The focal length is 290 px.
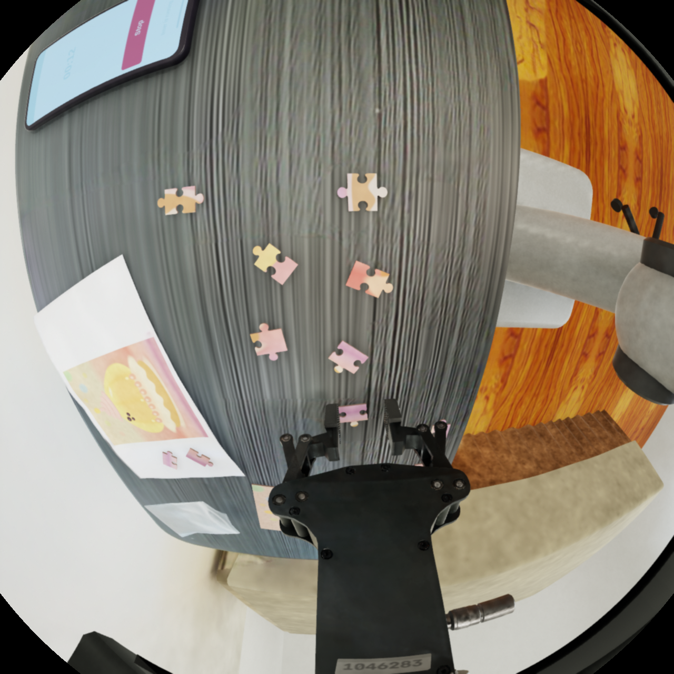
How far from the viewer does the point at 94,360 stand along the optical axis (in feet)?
0.615

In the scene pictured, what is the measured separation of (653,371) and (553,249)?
34.3 cm

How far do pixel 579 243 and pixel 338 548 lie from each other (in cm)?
57.8

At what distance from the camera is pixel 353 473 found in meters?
0.125

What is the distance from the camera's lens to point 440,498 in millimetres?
105

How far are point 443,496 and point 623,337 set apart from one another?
10.49 inches

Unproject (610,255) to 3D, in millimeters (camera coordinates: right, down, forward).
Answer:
(475, -142, 334)

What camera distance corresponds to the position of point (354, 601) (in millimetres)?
70

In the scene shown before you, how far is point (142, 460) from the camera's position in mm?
243

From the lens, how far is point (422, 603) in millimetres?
66

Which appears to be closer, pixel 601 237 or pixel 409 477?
pixel 409 477

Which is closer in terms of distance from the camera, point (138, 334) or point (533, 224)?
point (138, 334)

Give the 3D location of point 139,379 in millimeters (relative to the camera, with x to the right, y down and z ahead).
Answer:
(-159, 34, 196)

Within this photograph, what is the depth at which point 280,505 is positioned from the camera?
11.1 centimetres

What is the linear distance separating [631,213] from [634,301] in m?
1.127

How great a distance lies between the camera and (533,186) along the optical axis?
519 millimetres

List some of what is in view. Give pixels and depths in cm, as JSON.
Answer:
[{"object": "phone", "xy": [169, 54], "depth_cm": 8.9}, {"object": "clear plastic bag", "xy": [200, 514], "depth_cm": 28.2}, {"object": "white reference picture sheet", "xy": [76, 326], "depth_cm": 17.3}]

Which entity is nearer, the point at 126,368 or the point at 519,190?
the point at 126,368
